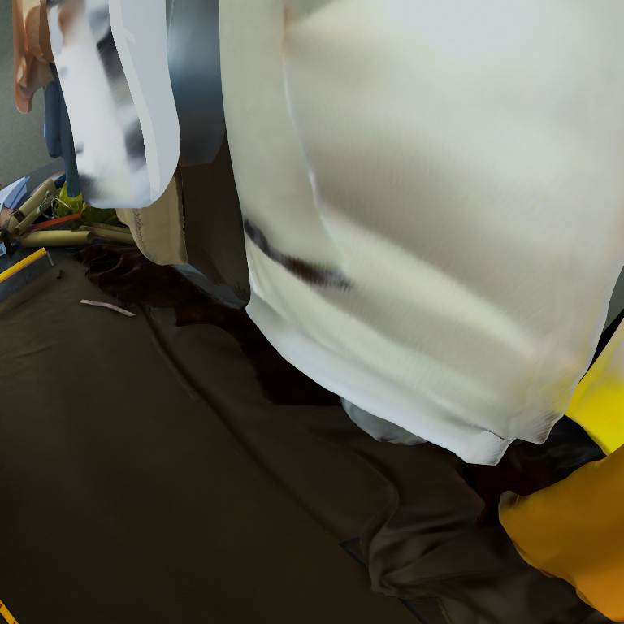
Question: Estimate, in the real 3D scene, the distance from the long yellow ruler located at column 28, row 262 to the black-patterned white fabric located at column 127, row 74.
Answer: 678 millimetres

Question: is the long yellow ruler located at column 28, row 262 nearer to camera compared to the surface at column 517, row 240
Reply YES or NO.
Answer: NO

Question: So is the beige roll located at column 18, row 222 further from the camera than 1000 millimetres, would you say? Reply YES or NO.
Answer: NO

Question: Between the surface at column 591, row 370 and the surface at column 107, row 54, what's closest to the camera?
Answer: the surface at column 107, row 54

